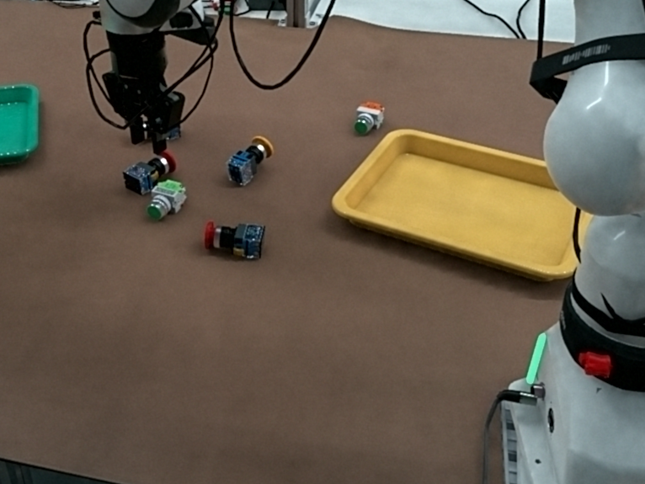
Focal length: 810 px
Input: Depth of the green button at (172, 194) from the viewer? In inches, please. Answer in a sentence.
Output: The green button at (172, 194) is at a depth of 45.0 in.
Input: Give me the range from the camera to the red button at (243, 235). In inches, please. Answer in a sentence.
Output: The camera's distance to the red button at (243, 235) comes out to 42.2 in.
Input: Compute the depth of the yellow tray at (476, 193) in camera coordinates. In inches, please. Answer in a sentence.
Output: The distance from the camera to the yellow tray at (476, 193) is 47.8 in.
Input: Which is closer to the camera if you compare the point at (328, 145) and the point at (509, 62)? Answer in a sentence.
Output: Of the point at (328, 145) and the point at (509, 62), the one in front from the camera's view is the point at (328, 145).
Input: Is the point at (530, 412) less than 20 in from the camera? (yes/no)
Output: No
Input: If you measured from the camera, how much farther would the point at (542, 214) be than the point at (557, 84)? In inches, please. Answer in a sentence.
Output: The depth gap between the point at (557, 84) and the farther point at (542, 214) is 17.8 in.
Input: Depth of the point at (493, 200) from the viewer? In inches, please. Answer in a sentence.
Output: The picture puts the point at (493, 200) at a depth of 47.2 in.
